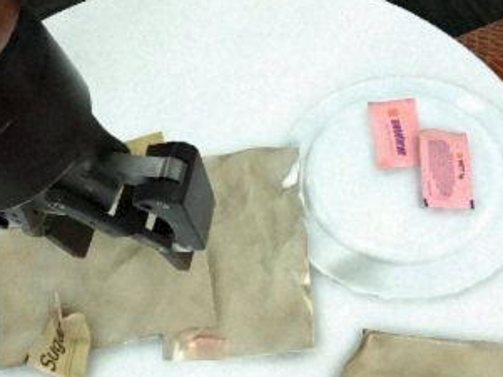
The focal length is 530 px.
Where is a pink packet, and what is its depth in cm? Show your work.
Pixel: (438, 147)
Edge pixels: (421, 170), (471, 168)
Size in pixels = sqrt((471 - 421)^2 + (170 - 168)^2) = 50 px
Physical size: about 3.5 cm
Depth = focal length * physical size / size in pixels = 530 * 3.5 / 50 = 37.1 cm
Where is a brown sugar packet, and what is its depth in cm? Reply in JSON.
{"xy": [66, 342], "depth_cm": 37.6}
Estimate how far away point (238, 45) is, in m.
0.483
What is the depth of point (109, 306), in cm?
38.9
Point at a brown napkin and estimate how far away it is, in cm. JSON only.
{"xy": [276, 236], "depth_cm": 39.0}
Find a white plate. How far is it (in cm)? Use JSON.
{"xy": [383, 231], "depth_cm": 36.9}
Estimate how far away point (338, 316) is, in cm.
36.6
